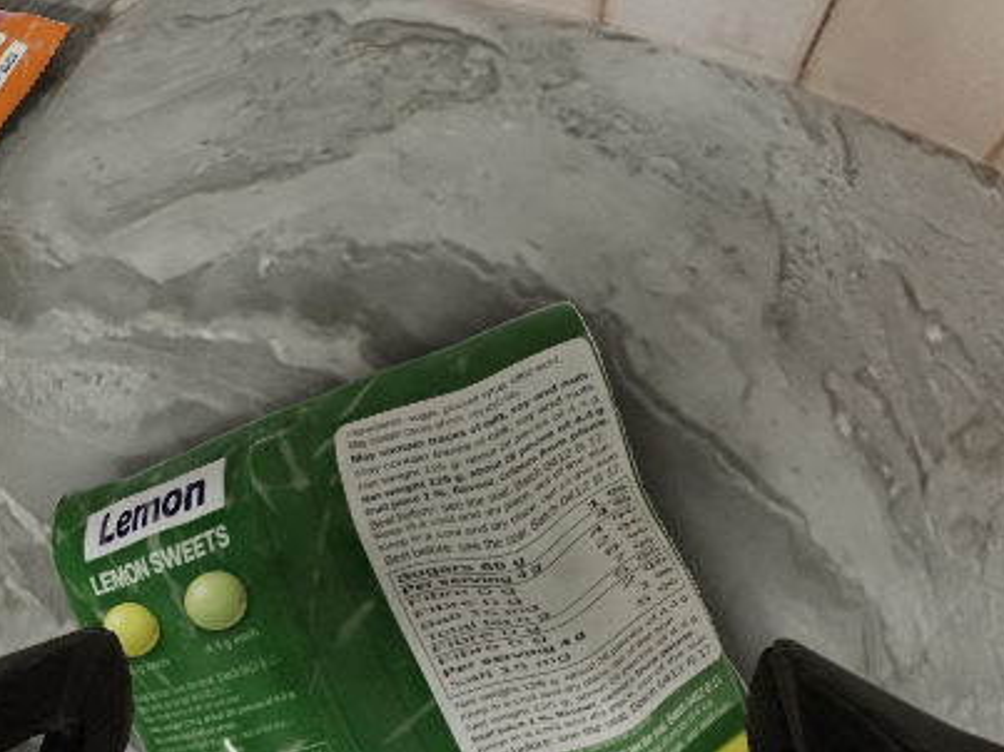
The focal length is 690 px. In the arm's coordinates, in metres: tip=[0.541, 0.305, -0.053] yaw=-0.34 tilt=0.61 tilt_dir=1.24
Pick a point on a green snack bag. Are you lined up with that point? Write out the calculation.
Green snack bag: at (452, 628)
Going straight down, the gripper lands at: (443, 668)
Gap right in the image: about 0.001 m
Gap up in the image: about 0.007 m
Image right, in the arm's axes = (cos(yaw), sin(yaw)) = (cos(-0.34), sin(-0.34)) = (0.943, -0.333)
Image up, in the arm's axes = (-sin(yaw), cos(yaw)) = (0.333, 0.943)
Move = gap right * image right + gap up * image up = 0.001 * (0.943, -0.333) + 0.007 * (0.333, 0.943) = (0.003, 0.006) m
Target = tip + move = (0.541, 0.305) + (0.003, 0.006) = (0.544, 0.311) m
Length of the move = sqrt(0.003^2 + 0.006^2) = 0.007 m
Lined up (within 0.02 m)? 0.007 < 0.02, so yes
